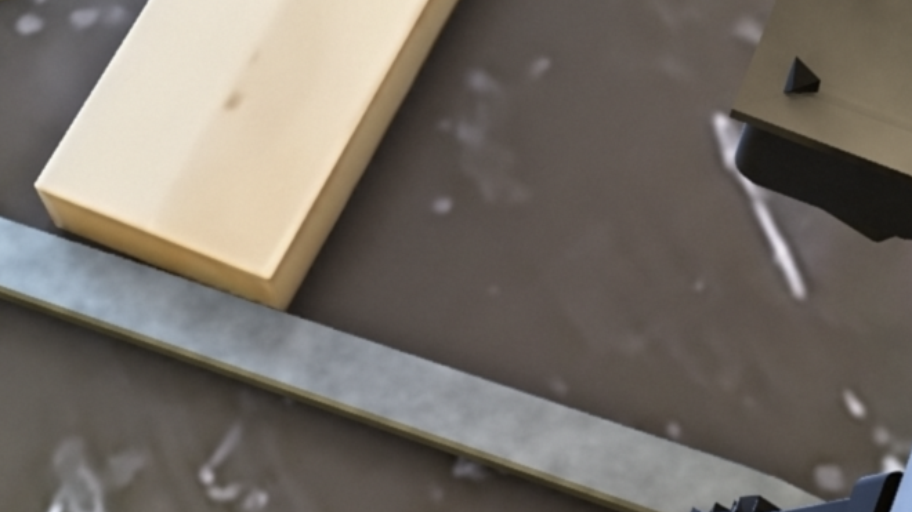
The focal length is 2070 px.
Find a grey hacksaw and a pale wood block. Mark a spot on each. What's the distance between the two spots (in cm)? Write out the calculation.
Grey hacksaw: pixel (131, 291), depth ≈ 40.0 cm
Pale wood block: pixel (303, 75), depth ≈ 40.3 cm
Difference across the image ≈ 5.4 cm
Depth difference = 40.3 - 40.0 = 0.3 cm
Straight-line distance = sqrt(difference across the image^2 + depth difference^2) = sqrt(5.4^2 + 0.3^2) = 5.4 cm
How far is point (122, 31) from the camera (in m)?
0.431
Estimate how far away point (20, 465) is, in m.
0.395
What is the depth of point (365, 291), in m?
0.402
